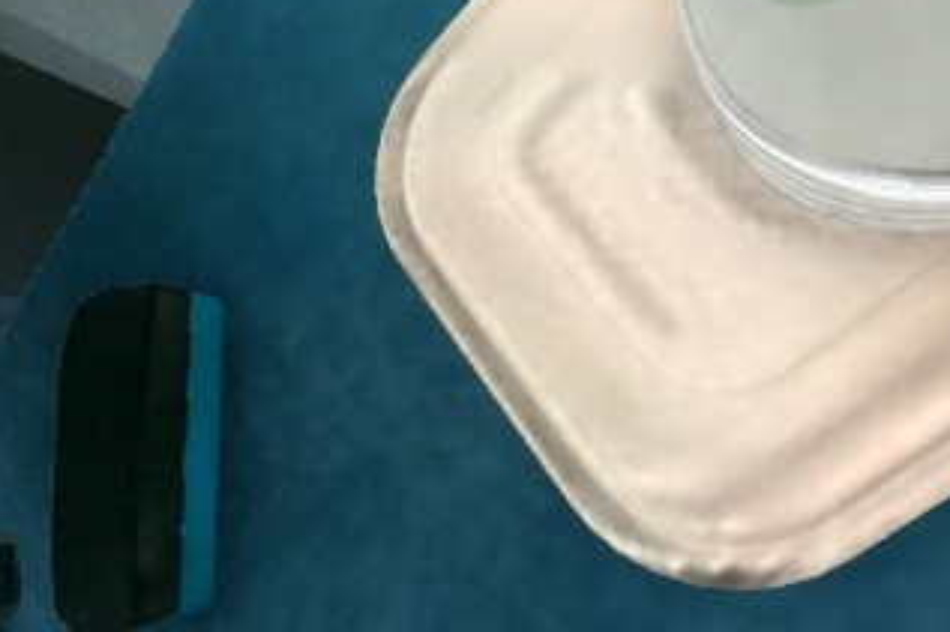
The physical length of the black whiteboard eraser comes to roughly 108 millimeters.
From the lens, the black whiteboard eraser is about 205 millimeters away.
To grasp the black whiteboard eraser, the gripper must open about 52 millimeters.
